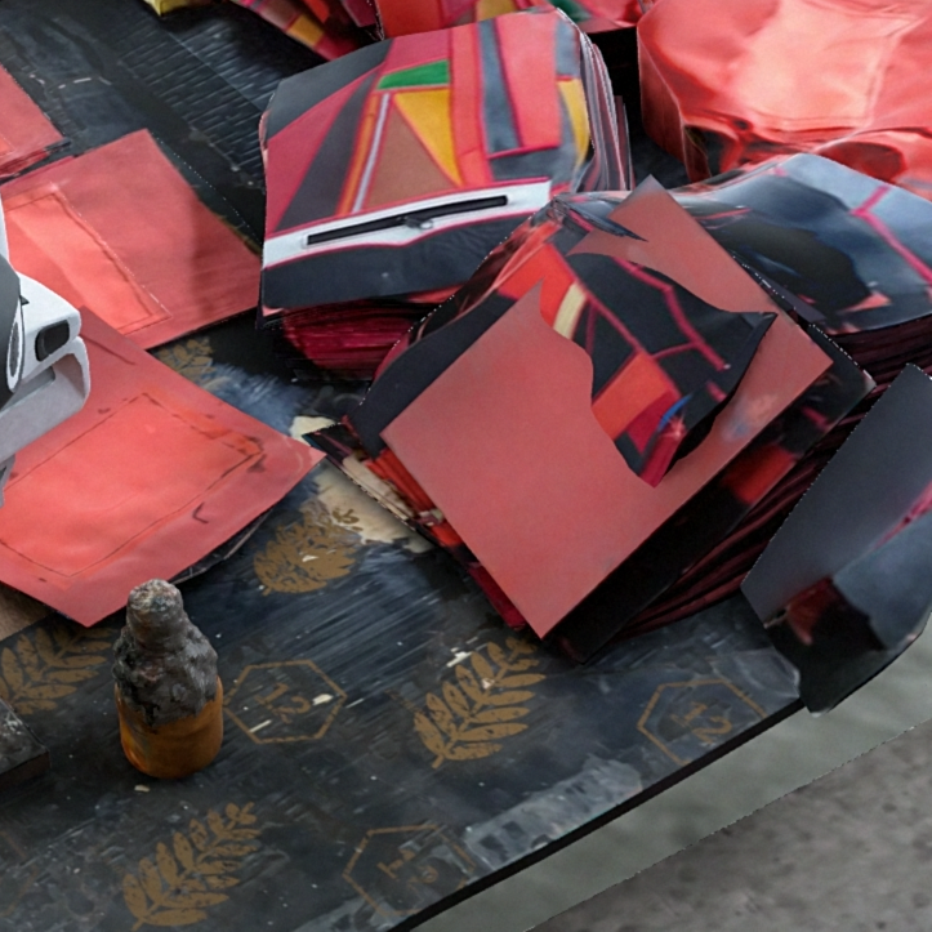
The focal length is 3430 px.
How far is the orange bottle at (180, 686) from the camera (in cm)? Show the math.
Physical size ≈ 6.3 cm
Edges: (114, 696), (220, 681)
Size in the image = sqrt((220 - 114)^2 + (696 - 681)^2) = 107 px
Distance = focal length * physical size / size in the image = 3430 * 6.3 / 107 = 202.0 cm
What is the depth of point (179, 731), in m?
2.015
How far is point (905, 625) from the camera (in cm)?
207.0
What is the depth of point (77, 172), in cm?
249.0
